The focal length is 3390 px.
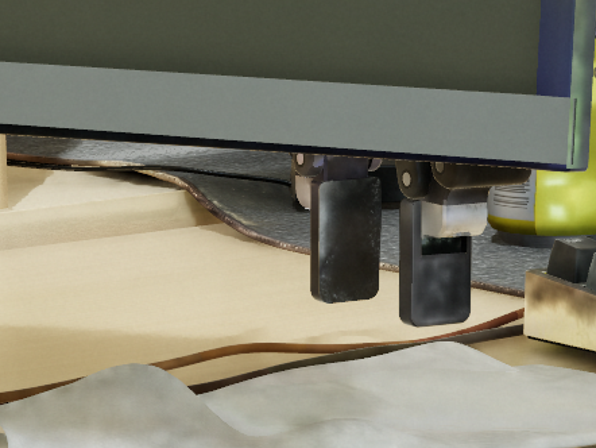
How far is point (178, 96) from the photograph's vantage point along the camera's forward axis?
844 millimetres

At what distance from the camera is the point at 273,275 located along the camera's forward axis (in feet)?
4.636

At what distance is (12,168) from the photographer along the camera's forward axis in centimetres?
165.0

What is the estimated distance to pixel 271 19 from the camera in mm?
836

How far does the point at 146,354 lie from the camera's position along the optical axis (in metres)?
1.242

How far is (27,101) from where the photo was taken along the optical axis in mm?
863

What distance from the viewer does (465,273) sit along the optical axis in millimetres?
1003

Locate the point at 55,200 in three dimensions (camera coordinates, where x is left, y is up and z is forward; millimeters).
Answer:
(109, 11, 1527)

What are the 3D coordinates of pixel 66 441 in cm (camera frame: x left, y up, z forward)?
(6.5, -6.2, 96.1)

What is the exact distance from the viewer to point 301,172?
1038 mm

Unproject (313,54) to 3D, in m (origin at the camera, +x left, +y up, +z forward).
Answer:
(-0.004, 0.041, 0.831)

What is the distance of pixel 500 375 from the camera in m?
1.171
